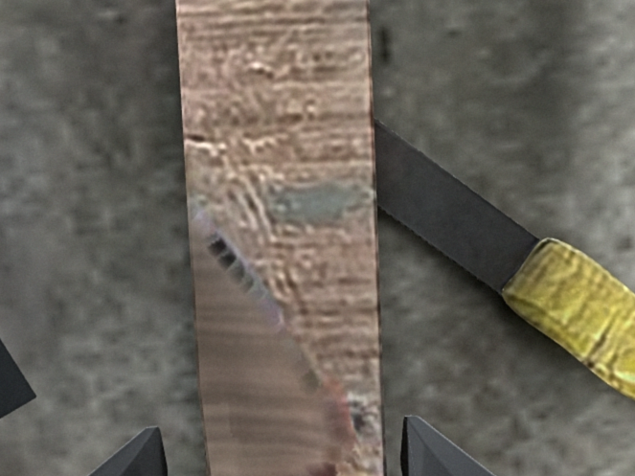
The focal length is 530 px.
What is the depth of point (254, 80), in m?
0.103
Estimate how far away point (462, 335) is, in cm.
14.1
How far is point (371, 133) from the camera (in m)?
0.103
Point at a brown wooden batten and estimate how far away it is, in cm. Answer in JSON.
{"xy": [313, 349], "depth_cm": 10.8}
